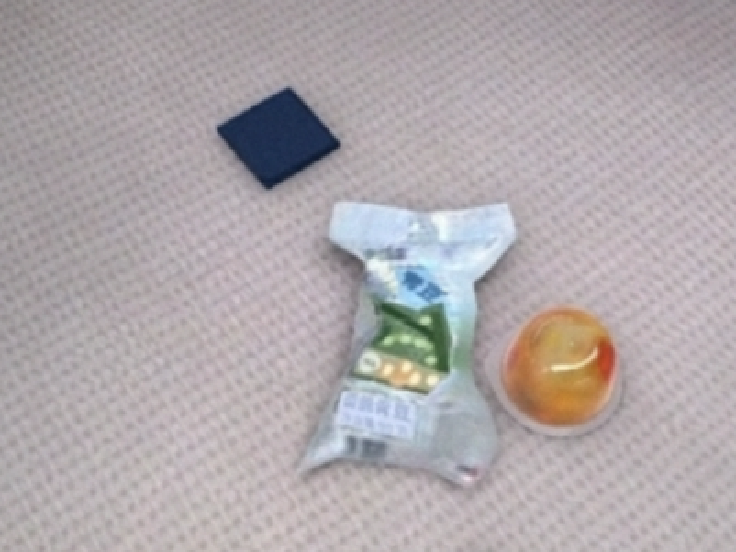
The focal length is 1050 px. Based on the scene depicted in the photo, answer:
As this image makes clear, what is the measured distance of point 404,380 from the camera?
2.137 feet

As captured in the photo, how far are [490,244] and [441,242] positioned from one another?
0.03 meters

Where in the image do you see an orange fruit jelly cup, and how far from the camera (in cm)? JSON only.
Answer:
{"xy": [569, 378], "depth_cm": 63.4}

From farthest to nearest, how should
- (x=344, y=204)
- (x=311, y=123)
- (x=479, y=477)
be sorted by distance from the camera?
(x=311, y=123), (x=344, y=204), (x=479, y=477)

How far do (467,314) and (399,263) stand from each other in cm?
5.7

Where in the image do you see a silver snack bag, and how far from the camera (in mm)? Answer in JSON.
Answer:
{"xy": [402, 420], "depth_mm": 648}

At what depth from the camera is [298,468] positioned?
64.7 cm

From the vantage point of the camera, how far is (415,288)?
26.69 inches

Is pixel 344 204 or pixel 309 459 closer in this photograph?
pixel 309 459

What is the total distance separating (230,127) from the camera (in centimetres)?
77.2

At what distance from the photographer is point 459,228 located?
2.331 feet

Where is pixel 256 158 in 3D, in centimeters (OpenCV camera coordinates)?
(-8.0, -8.4, 75.8)

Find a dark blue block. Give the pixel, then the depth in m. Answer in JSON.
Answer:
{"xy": [285, 145], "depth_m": 0.765}

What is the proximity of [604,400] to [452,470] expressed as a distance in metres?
0.11

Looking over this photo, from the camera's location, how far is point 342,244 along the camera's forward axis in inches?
27.77

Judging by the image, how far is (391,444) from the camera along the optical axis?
25.68 inches

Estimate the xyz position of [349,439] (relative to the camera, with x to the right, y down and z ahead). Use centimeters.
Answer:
(-1.1, 10.2, 65.2)

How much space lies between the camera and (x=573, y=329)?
648mm

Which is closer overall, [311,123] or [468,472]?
[468,472]
